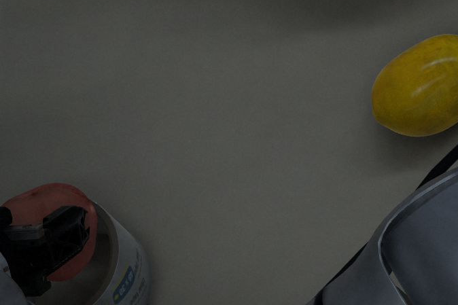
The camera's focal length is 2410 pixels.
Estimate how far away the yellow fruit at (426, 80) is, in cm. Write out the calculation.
Actual span ~ 5.3 cm
Edge pixels: (406, 50), (455, 123)
Span in pixels = sqrt((455 - 406)**2 + (123 - 50)**2) = 88 px
Depth = focal length * actual span / span in pixels = 2410 * 5.3 / 88 = 145.1 cm
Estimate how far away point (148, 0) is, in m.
1.575
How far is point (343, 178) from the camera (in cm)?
146.4
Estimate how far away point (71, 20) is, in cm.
158.9
